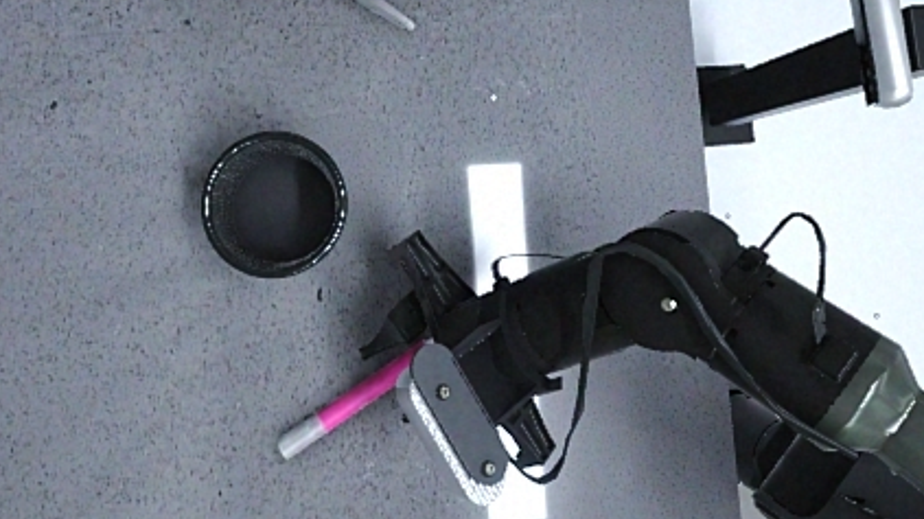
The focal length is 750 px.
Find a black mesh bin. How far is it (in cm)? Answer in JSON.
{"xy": [298, 198], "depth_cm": 55.0}
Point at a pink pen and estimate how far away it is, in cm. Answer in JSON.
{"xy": [377, 386], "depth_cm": 53.1}
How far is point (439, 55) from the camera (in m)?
0.58
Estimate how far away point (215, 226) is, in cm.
46.1
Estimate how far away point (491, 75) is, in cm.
57.8
